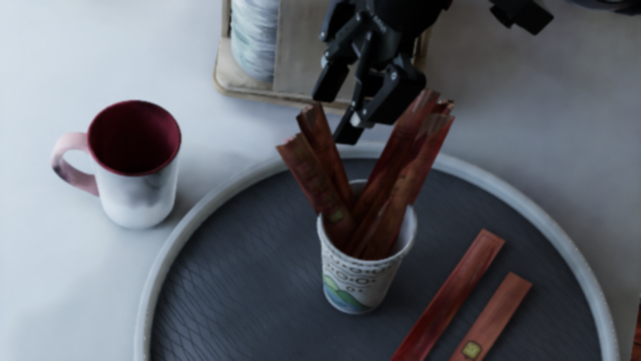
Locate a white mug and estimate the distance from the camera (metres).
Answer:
(143, 142), 1.424 metres

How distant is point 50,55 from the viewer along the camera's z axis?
1.535m

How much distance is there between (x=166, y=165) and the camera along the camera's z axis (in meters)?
1.341

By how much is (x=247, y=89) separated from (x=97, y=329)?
299mm

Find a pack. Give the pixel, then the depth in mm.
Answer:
[451, 299], 1376 mm

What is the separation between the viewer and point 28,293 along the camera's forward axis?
4.525 ft

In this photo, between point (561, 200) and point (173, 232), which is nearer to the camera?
point (173, 232)

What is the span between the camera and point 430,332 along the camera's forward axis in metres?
1.355

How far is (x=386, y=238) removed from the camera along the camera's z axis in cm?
132.4

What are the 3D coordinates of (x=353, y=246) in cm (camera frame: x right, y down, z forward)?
(3.0, 6.0, 132.5)

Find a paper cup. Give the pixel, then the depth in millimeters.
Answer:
(410, 214), 1292 millimeters

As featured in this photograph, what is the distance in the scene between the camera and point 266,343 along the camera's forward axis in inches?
52.81

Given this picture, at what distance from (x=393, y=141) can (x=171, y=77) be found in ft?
1.163

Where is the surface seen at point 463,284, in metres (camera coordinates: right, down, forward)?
(0.137, 0.099, 1.386)

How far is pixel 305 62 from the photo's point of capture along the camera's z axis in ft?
4.748

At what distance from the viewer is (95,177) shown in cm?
138.5

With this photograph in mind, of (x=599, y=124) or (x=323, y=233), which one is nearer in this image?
(x=323, y=233)

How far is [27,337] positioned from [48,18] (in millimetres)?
384

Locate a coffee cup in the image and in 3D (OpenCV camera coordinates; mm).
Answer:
(355, 291), at (31, 101, 1316)

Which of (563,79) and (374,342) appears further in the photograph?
(563,79)

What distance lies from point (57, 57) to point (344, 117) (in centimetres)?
46.7
